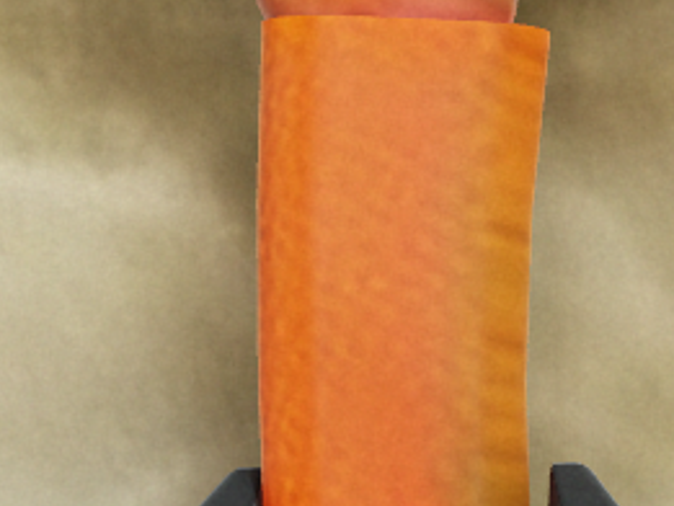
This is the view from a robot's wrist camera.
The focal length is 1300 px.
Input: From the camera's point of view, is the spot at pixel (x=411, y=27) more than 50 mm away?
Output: yes
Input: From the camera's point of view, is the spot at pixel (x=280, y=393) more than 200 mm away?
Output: no
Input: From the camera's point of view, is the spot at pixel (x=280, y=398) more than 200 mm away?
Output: no
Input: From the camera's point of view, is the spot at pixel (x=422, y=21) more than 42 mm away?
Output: yes
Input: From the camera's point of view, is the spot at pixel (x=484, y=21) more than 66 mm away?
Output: yes
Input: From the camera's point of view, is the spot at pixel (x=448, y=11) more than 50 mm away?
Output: yes
